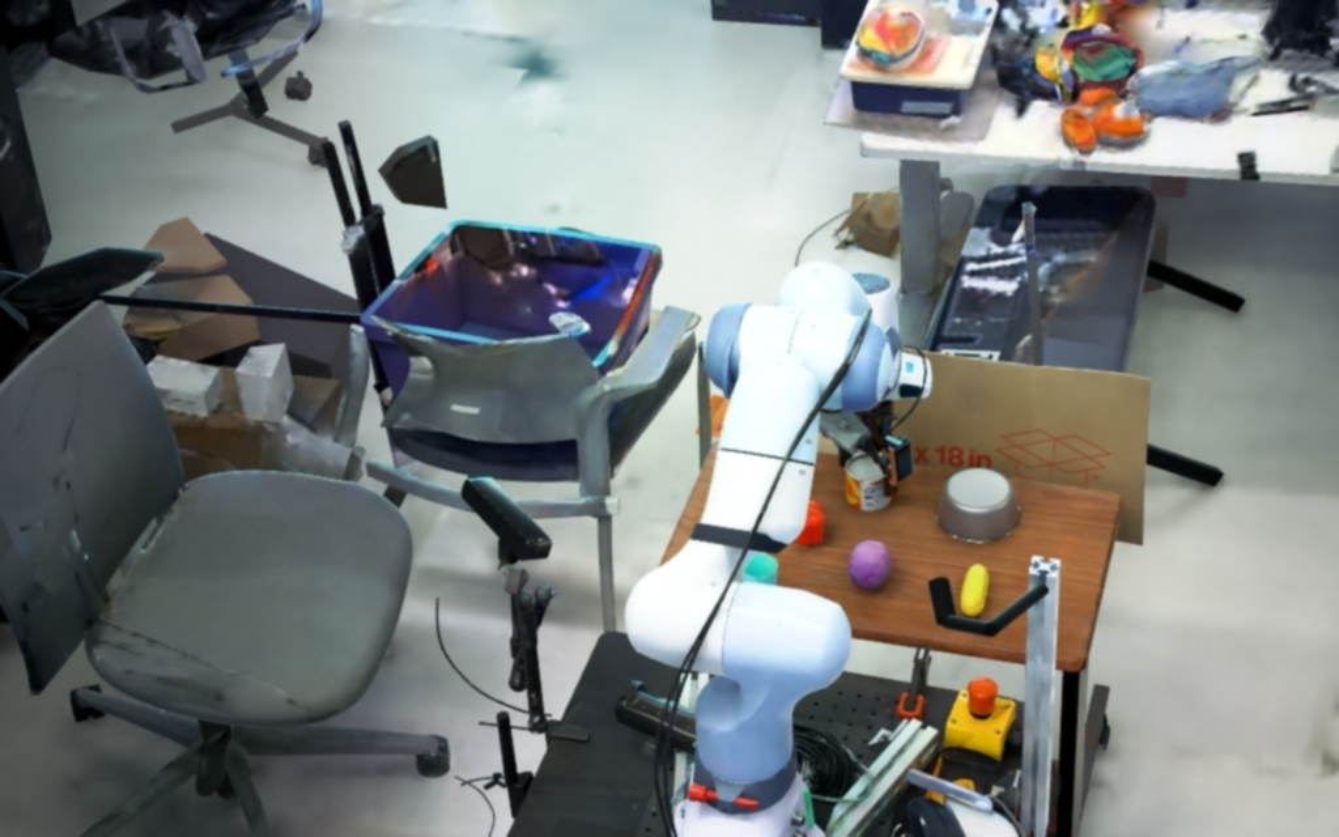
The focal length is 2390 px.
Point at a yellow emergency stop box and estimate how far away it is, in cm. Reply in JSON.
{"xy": [972, 714], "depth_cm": 299.2}
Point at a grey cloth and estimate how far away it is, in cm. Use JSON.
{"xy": [1157, 93], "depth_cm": 435.5}
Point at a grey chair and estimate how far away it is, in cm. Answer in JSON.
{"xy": [479, 386], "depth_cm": 368.7}
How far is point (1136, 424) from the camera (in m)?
3.344
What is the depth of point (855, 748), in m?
3.029
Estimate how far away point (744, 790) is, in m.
2.746
